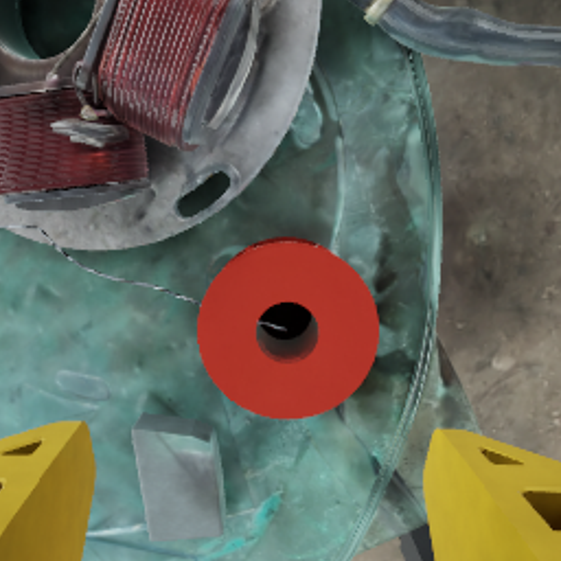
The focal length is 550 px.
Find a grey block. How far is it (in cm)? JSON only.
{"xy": [176, 467], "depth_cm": 16.0}
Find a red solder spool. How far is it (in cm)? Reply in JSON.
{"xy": [253, 373], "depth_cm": 14.2}
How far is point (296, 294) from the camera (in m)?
0.138
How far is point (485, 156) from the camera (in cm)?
59.5
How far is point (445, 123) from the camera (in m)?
0.592
